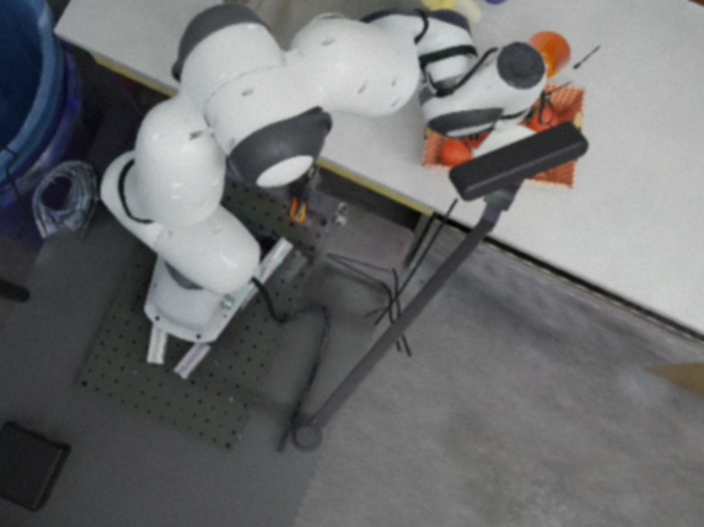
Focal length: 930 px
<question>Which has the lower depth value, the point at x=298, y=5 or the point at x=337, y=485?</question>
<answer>the point at x=298, y=5</answer>
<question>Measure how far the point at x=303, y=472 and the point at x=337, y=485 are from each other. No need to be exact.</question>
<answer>0.8 metres</answer>
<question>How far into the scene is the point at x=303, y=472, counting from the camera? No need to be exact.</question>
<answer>1.7 metres</answer>
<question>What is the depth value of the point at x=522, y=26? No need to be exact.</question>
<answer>1.7 metres</answer>
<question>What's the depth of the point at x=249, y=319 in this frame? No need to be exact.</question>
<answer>1.7 metres</answer>
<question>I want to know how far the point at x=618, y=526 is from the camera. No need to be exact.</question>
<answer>2.4 metres</answer>
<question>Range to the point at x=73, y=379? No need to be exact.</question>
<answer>1.7 metres</answer>
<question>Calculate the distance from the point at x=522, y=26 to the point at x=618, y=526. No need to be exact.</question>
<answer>1.4 metres</answer>
